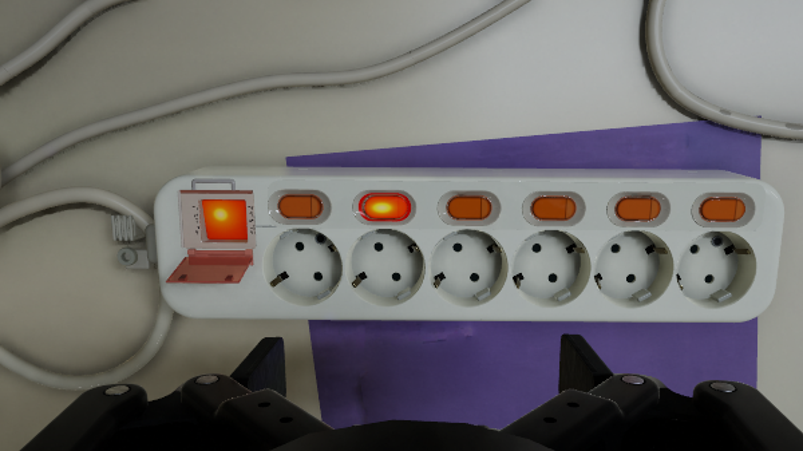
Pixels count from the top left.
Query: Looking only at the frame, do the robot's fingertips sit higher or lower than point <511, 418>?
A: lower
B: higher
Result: B
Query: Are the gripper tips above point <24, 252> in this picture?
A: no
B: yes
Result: A
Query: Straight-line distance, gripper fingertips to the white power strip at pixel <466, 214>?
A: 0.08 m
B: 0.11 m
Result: B
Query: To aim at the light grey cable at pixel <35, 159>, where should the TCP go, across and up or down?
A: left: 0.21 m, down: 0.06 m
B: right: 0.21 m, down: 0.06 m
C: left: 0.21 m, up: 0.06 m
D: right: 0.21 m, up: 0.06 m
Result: C
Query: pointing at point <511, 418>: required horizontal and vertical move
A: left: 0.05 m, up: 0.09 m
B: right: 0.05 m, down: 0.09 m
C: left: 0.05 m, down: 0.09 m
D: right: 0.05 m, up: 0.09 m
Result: B
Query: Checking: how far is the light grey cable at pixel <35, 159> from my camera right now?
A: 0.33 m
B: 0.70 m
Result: A
